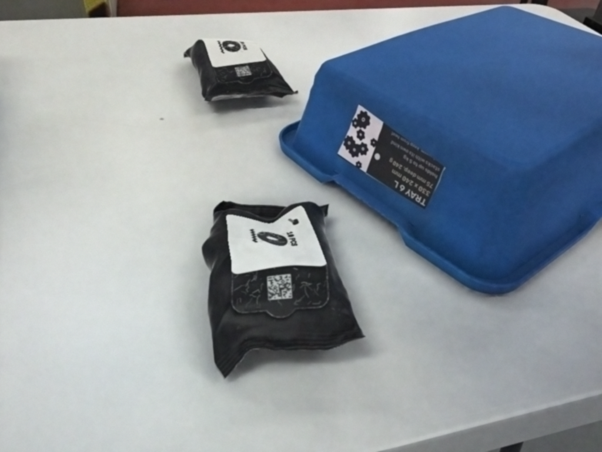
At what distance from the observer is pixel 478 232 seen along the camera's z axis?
1.069 ft

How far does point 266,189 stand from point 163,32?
34.3cm

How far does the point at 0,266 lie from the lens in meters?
0.327

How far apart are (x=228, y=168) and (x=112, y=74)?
0.214m

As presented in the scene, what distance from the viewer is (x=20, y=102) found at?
1.590ft

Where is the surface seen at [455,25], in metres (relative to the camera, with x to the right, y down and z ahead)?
(0.145, -0.187, 0.475)

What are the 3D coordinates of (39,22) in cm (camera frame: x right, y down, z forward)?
(-32.6, -25.3, 63.3)

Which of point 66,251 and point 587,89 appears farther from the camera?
point 587,89

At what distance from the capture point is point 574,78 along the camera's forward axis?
0.399 metres

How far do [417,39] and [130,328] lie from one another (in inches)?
13.12

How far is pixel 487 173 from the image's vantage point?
312 millimetres

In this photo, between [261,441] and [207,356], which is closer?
[261,441]

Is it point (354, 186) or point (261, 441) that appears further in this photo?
point (354, 186)

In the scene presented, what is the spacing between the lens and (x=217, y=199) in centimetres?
39.0

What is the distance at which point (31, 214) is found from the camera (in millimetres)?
366

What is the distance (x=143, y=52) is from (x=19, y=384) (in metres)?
0.424

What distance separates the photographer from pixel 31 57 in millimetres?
557
